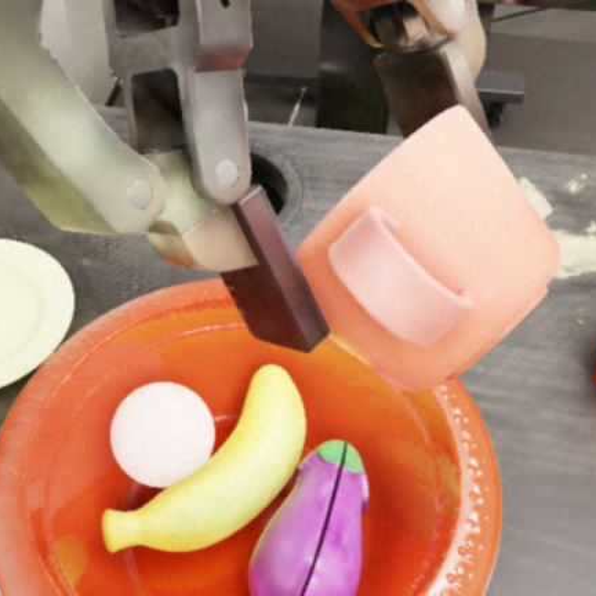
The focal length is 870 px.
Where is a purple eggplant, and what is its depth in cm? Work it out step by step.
Pixel: (318, 531)
Endpoints: (273, 515), (361, 524)
Size in pixels = sqrt((361 - 273)^2 + (524 - 515)^2) = 88 px
Actual size ≈ 3.1 cm
Distance = focal length * actual size / size in pixels = 870 * 3.1 / 88 = 30.6 cm
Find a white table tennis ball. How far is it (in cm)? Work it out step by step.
Pixel: (155, 446)
Endpoints: (117, 462), (205, 403)
Size in pixels = sqrt((205 - 117)^2 + (462 - 403)^2) = 106 px
Actual size ≈ 3.9 cm
Distance = focal length * actual size / size in pixels = 870 * 3.9 / 106 = 32.0 cm
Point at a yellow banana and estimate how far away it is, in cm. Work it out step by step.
Pixel: (254, 471)
Endpoints: (145, 546), (302, 402)
Size in pixels = sqrt((302 - 145)^2 + (546 - 402)^2) = 213 px
Actual size ≈ 8.0 cm
Distance = focal length * actual size / size in pixels = 870 * 8.0 / 213 = 32.7 cm
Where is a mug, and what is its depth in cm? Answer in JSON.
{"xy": [411, 301], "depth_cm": 15.1}
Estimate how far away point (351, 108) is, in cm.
79.2
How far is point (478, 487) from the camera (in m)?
0.29
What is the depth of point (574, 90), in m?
1.75
